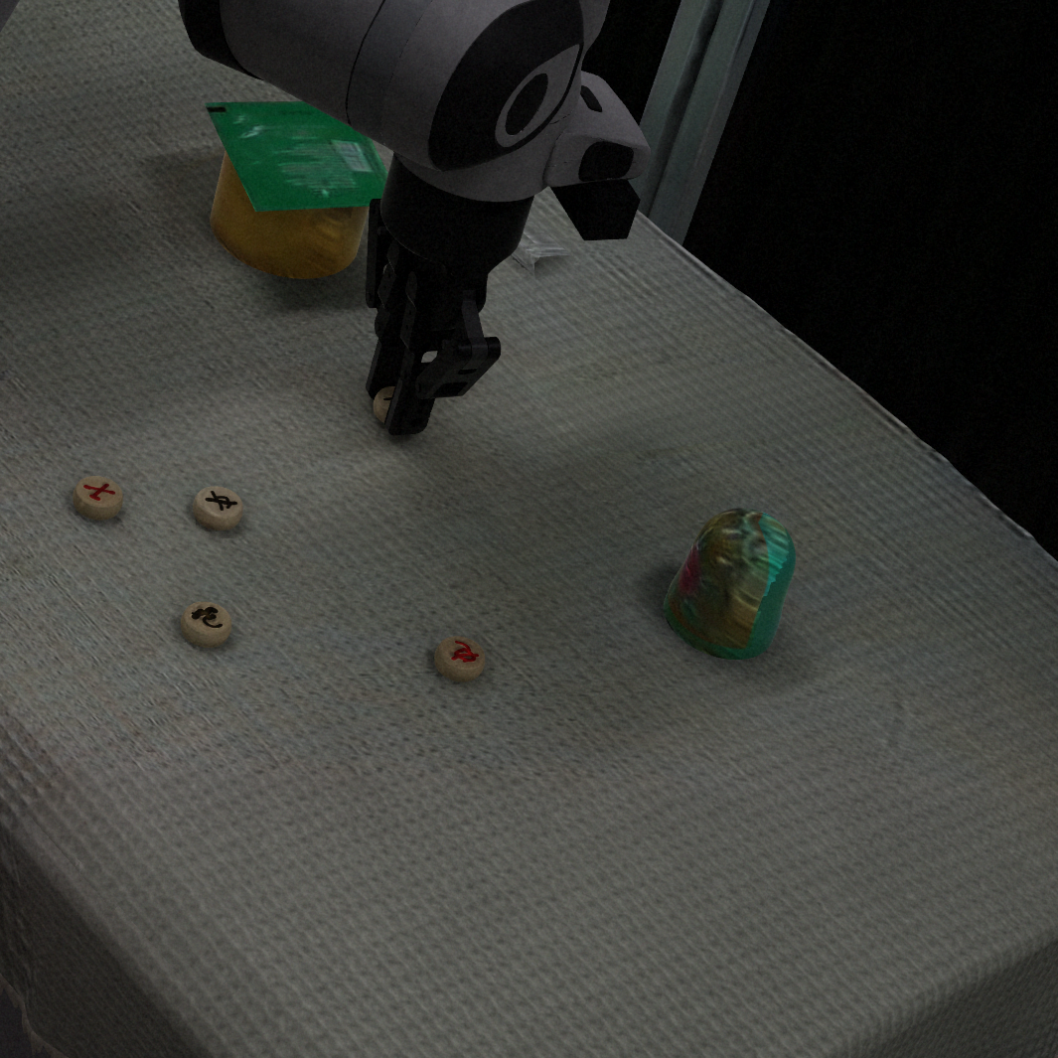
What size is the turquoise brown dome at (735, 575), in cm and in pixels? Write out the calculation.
True span ≈ 7.9 cm
Edges: (705, 653), (761, 511)
Span in the image = sqrt((761 - 705)^2 + (653 - 511)^2) = 153 px
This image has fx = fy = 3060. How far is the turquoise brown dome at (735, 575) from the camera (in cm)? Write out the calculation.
Distance = focal length * true span / span in the image = 3060 * 7.9 / 153 = 158.0 cm
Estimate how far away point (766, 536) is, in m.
1.560
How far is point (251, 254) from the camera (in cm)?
173.4
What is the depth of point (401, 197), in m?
1.544
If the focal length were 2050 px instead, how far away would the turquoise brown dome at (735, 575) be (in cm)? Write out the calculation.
Distance = focal length * true span / span in the image = 2050 * 7.9 / 153 = 105.8 cm
